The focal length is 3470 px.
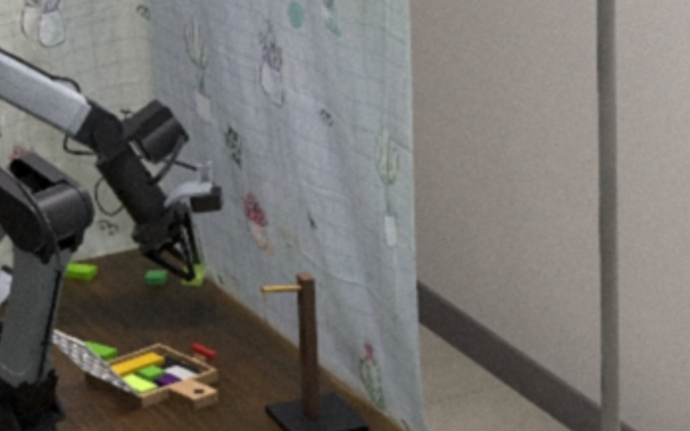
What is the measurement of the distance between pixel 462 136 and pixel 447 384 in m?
0.46

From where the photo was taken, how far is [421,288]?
671.3 cm

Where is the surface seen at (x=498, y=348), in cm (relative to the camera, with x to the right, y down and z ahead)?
(28.6, 24.7, 645.3)

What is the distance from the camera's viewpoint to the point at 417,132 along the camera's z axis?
6625mm

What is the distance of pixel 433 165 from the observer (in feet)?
21.62

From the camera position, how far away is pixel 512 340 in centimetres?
642.1

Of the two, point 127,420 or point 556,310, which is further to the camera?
point 556,310

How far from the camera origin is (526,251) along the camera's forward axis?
630.0 centimetres

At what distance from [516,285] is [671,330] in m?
0.56

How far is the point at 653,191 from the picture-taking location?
19.127ft

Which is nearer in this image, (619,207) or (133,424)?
(133,424)

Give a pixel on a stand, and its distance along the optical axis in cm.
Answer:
(302, 428), 445.7 cm

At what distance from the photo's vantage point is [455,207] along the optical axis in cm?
653.7

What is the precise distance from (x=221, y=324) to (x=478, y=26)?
5.287 feet

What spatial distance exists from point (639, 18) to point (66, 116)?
140.3cm

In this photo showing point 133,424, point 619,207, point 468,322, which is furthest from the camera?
point 468,322

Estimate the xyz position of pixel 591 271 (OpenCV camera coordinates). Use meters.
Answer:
(0.433, 0.097, 6.084)

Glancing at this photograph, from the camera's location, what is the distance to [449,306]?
21.701 ft
